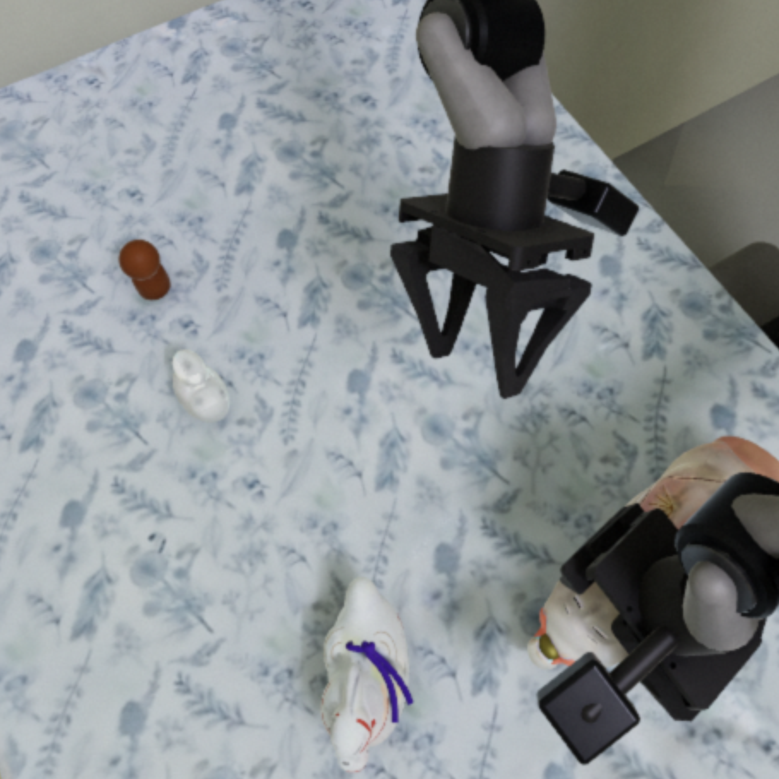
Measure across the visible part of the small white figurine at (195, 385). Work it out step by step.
Physical size ~ 6.3 cm
Edge pixels: (172, 363), (225, 415)
Apparent size = sqrt((225 - 172)**2 + (415 - 363)**2) = 74 px
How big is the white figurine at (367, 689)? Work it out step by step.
Physical size ~ 11.6 cm
Edge pixels: (363, 768), (373, 584)
Apparent size = sqrt((373 - 363)**2 + (768 - 584)**2) = 184 px
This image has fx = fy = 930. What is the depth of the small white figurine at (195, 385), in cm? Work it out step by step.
Distance = focal length * physical size / apparent size = 930 * 6.3 / 74 = 79.2 cm
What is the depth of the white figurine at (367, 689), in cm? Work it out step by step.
Distance = focal length * physical size / apparent size = 930 * 11.6 / 184 = 58.6 cm
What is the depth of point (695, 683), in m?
0.55
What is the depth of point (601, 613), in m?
0.62
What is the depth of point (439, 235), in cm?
52.5
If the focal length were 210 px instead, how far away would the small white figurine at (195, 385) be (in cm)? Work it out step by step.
Distance = focal length * physical size / apparent size = 210 * 6.3 / 74 = 17.9 cm
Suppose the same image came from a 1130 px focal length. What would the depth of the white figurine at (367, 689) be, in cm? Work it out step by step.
Distance = focal length * physical size / apparent size = 1130 * 11.6 / 184 = 71.2 cm
